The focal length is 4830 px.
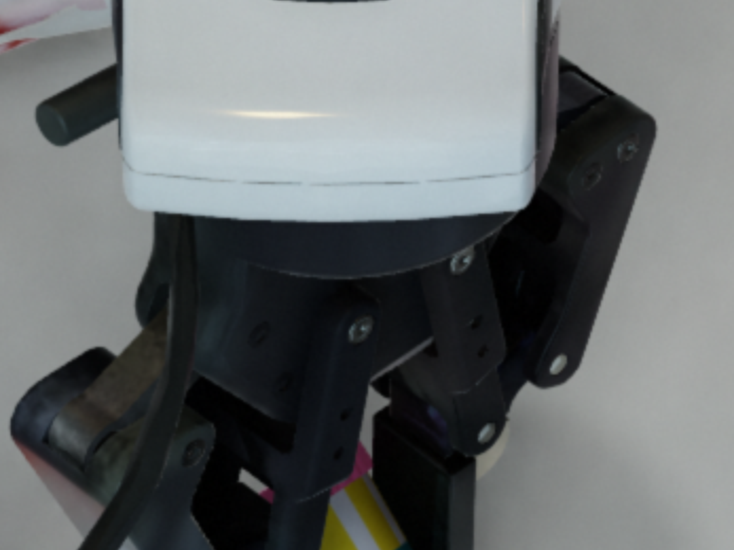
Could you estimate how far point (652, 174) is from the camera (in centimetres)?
104.2

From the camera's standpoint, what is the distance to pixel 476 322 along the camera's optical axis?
2.885 ft

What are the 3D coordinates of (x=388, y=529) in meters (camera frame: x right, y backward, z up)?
(0.004, -0.925, -0.049)

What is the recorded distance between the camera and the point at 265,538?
2.894ft

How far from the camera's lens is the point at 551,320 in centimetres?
90.9

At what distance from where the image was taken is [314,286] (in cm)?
84.5

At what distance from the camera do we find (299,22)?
742 millimetres

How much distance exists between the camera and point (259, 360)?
845 millimetres

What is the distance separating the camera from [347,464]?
870 millimetres

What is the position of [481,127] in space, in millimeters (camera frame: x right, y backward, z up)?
(17, -735, 22)

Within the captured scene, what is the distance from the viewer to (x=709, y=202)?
1.04 metres
